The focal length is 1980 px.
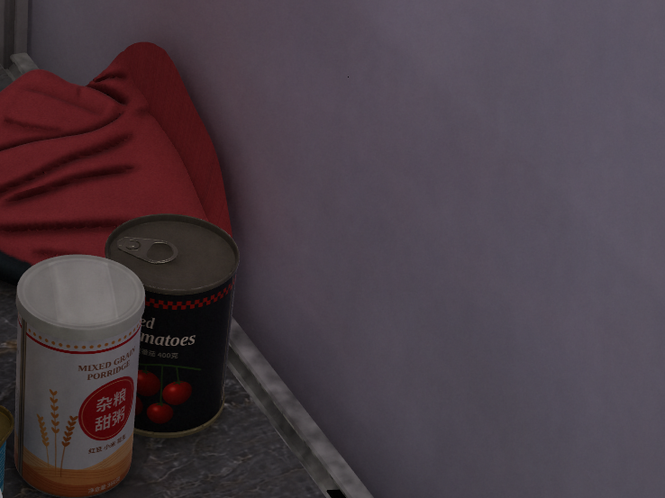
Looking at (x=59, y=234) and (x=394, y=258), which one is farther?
(x=59, y=234)

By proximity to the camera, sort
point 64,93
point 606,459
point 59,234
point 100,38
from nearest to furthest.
point 606,459 → point 59,234 → point 64,93 → point 100,38

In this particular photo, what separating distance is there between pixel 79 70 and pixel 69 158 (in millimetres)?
209

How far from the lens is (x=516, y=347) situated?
1.01 m

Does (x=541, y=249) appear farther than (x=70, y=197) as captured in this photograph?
No

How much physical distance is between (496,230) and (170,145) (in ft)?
1.14

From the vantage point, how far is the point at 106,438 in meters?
1.04

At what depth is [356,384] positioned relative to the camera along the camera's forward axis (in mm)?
1171

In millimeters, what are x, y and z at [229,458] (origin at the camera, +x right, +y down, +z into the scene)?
(-58, 117, 1105)

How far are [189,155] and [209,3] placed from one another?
9.9 centimetres

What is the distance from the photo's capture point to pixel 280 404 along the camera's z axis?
1205 millimetres

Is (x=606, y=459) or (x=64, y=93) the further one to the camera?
(x=64, y=93)

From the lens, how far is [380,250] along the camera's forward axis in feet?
3.65

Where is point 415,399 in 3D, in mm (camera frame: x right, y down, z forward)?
(47, 84, 1111)

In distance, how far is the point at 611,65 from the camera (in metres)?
0.89

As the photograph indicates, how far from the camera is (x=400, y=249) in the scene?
43.03 inches

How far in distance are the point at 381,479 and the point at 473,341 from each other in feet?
0.52

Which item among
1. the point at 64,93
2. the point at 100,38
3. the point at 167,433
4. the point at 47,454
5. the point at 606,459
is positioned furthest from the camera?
the point at 100,38

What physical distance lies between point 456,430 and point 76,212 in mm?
296

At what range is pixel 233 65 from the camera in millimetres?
1232

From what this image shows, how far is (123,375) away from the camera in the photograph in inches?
40.49

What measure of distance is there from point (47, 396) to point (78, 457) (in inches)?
1.65

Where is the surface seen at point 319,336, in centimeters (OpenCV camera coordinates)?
(-0.8, 5.3, 120.1)
